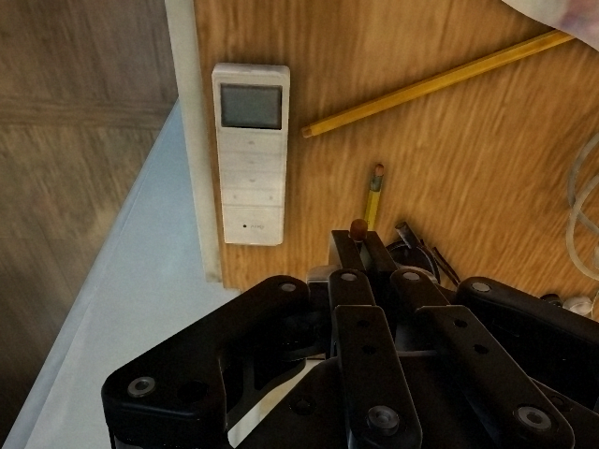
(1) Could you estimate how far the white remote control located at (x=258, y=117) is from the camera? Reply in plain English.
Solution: In camera coordinates, the white remote control located at (x=258, y=117) has a depth of 24.6 cm.
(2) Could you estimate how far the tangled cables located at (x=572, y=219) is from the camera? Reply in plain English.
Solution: In camera coordinates, the tangled cables located at (x=572, y=219) has a depth of 26.7 cm.
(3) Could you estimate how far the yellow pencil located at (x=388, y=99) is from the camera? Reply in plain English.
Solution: In camera coordinates, the yellow pencil located at (x=388, y=99) has a depth of 24.9 cm.
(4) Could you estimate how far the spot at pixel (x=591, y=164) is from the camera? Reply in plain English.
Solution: In camera coordinates, the spot at pixel (x=591, y=164) has a depth of 29.0 cm.
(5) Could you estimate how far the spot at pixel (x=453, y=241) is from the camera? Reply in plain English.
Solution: In camera coordinates, the spot at pixel (x=453, y=241) has a depth of 33.7 cm.
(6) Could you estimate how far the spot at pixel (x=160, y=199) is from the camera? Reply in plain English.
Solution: In camera coordinates, the spot at pixel (x=160, y=199) has a depth of 46.3 cm.
